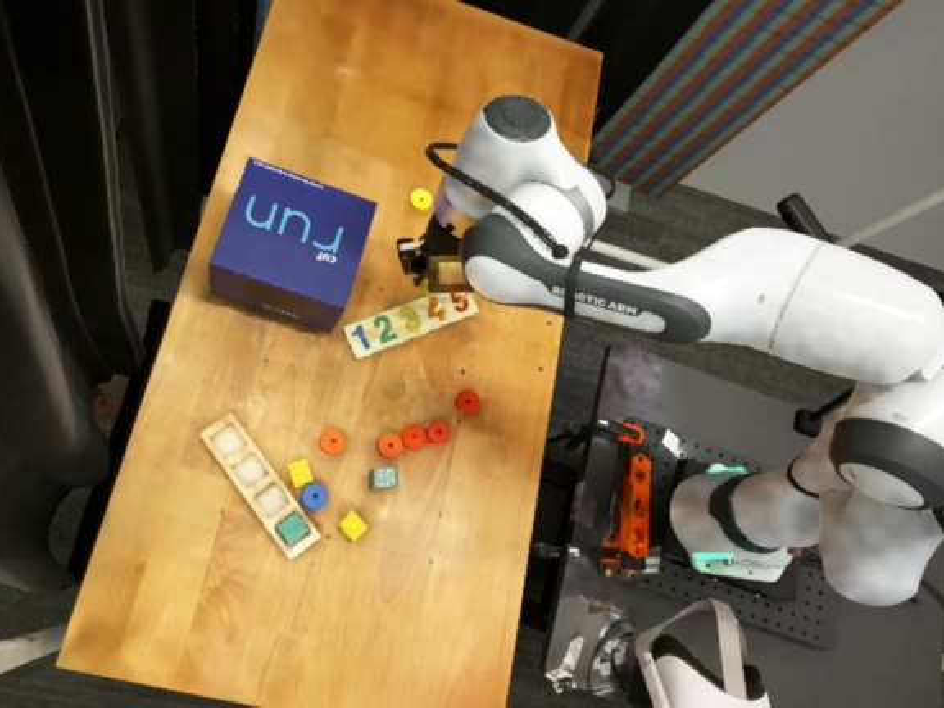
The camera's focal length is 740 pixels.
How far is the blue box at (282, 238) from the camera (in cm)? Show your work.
Actual span ≈ 18.9 cm
Edges: (226, 219), (358, 265)
Span in the image = sqrt((358 - 226)^2 + (265 - 219)^2) = 140 px
Distance = focal length * actual span / span in the image = 740 * 18.9 / 140 = 99.9 cm
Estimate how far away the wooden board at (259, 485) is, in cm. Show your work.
Actual span ≈ 21.3 cm
Edges: (214, 423), (305, 548)
Span in the image = sqrt((305 - 214)^2 + (548 - 423)^2) = 155 px
Distance = focal length * actual span / span in the image = 740 * 21.3 / 155 = 101.7 cm
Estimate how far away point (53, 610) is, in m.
1.705
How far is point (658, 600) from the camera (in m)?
1.265
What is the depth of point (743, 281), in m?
0.655
